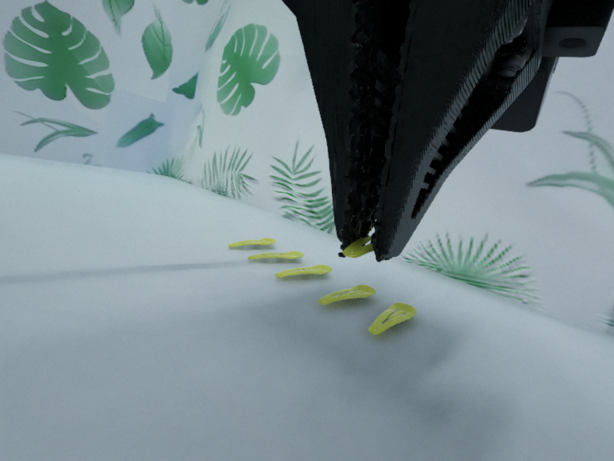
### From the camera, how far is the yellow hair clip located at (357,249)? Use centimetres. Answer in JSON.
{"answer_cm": 10.3}

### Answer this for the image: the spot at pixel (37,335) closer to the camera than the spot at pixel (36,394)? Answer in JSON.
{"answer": false}

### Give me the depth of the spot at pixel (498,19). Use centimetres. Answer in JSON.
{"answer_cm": 6.5}

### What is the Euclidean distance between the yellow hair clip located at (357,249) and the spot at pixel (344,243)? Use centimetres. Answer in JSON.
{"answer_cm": 0.6}

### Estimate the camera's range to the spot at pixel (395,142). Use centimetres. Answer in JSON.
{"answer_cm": 8.5}

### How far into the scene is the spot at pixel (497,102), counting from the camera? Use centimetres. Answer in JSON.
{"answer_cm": 10.5}

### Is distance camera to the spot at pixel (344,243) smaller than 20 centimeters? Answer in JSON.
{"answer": true}

